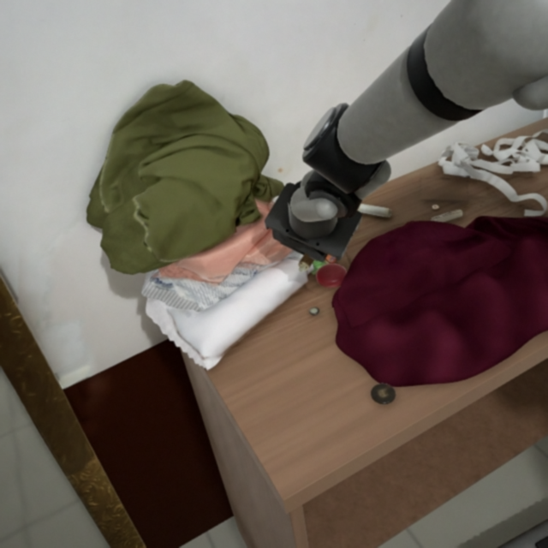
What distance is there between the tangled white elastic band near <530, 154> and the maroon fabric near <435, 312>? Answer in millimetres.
Estimated: 494 millimeters.
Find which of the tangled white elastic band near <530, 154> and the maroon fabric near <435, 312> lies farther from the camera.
The tangled white elastic band, by depth.
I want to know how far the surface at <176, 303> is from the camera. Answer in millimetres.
I'd say 752 millimeters.
